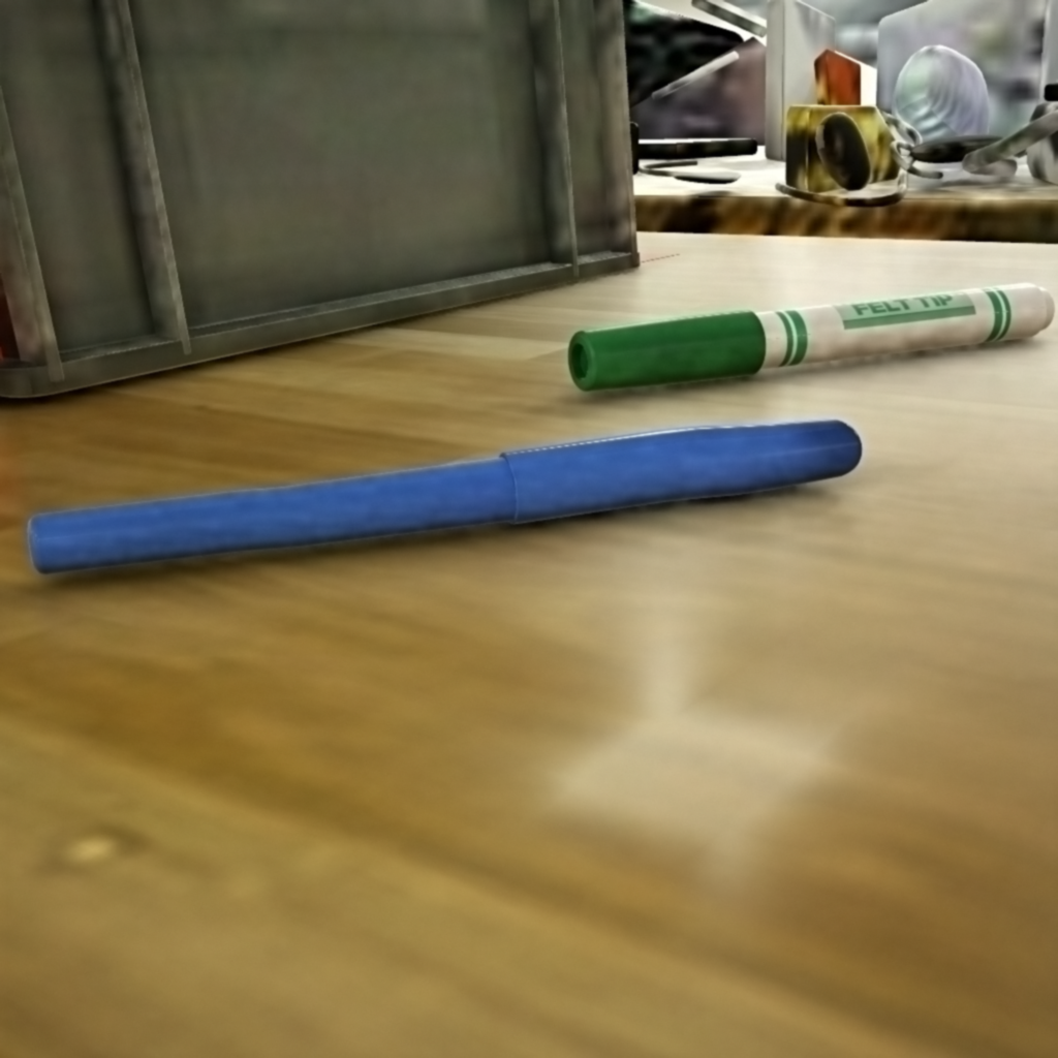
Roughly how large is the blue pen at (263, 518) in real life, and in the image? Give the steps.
Real size ≈ 7.5 cm
Edge pixels: (29, 547), (514, 488)
Size in the image = √((514 - 29)² + (547 - 488)²) = 489 px
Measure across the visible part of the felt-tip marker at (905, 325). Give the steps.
Real size ≈ 1.4 cm
Edge pixels: (902, 296), (908, 351)
Size in the image = √((908 - 902)² + (351 - 296)²) = 55 px
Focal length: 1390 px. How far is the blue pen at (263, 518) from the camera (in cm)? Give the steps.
Depth = focal length · real size / size in the image = 1390 · 7.5 / 489 = 21.3 cm
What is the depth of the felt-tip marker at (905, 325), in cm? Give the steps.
Depth = focal length · real size / size in the image = 1390 · 1.4 / 55 = 35.4 cm
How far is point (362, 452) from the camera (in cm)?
28.6
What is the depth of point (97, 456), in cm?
29.1
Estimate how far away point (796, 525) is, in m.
0.23
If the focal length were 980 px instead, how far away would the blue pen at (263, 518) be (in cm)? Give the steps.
Depth = focal length · real size / size in the image = 980 · 7.5 / 489 = 15.0 cm
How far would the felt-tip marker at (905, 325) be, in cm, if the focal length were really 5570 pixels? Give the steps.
Depth = focal length · real size / size in the image = 5570 · 1.4 / 55 = 141.8 cm
